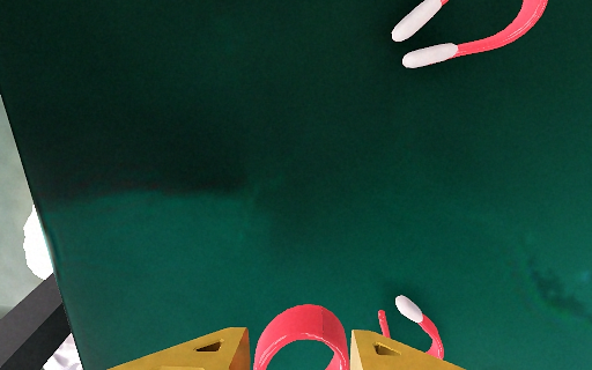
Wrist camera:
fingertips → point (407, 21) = 8.9 centimeters
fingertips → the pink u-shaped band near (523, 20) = 10.4 centimeters
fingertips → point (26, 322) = 37.7 centimeters
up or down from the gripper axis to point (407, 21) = up
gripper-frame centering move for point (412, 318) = right 4.3 centimeters, down 3.3 centimeters
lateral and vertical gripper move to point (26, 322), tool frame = left 26.8 centimeters, down 18.4 centimeters
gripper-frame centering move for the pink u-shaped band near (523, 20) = right 5.9 centimeters, up 7.4 centimeters
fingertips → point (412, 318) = 7.1 centimeters
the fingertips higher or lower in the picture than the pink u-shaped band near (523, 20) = lower
